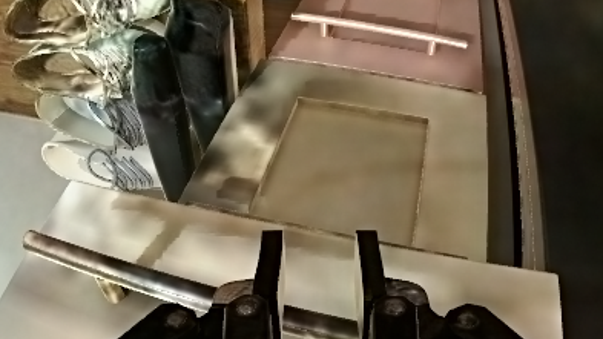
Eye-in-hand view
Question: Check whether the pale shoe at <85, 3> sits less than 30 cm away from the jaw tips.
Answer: No

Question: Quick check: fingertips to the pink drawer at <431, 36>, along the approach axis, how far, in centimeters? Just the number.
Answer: 38.6

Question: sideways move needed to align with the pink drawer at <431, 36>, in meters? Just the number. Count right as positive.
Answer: 0.130

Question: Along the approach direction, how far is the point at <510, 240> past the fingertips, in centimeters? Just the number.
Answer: 12.8

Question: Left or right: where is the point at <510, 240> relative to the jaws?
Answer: right

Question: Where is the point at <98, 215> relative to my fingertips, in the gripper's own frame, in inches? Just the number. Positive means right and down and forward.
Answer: (-4.2, 0.6, 2.0)

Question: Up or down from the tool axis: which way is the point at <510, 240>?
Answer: down

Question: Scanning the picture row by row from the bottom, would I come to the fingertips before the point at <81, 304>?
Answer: No

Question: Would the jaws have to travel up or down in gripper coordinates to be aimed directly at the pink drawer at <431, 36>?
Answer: up

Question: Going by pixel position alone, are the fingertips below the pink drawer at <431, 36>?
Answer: Yes

